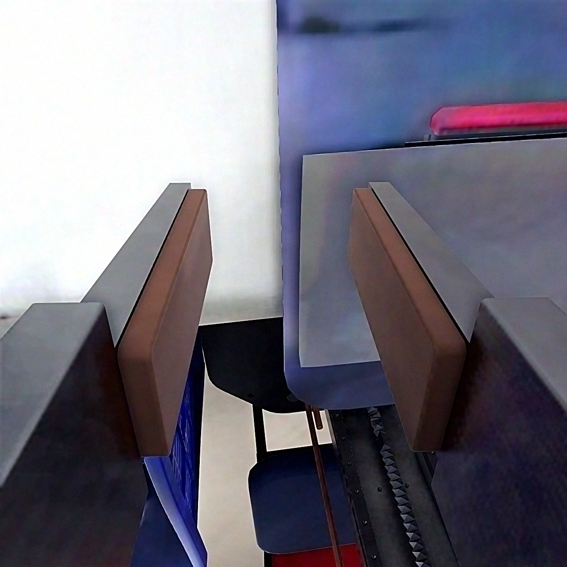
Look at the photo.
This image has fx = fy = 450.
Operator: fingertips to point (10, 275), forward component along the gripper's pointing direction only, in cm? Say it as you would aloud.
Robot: Four centimetres
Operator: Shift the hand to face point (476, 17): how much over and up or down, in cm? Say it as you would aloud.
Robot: Right: four centimetres, then up: three centimetres
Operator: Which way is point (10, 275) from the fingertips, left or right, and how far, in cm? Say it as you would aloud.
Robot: Left: eight centimetres
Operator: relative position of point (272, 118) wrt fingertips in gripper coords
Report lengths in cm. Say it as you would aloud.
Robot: Left: zero centimetres, then up: one centimetre, then forward: four centimetres
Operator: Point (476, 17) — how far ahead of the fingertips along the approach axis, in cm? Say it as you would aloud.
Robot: Four centimetres
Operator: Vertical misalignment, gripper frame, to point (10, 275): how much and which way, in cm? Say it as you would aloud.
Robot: Down: three centimetres
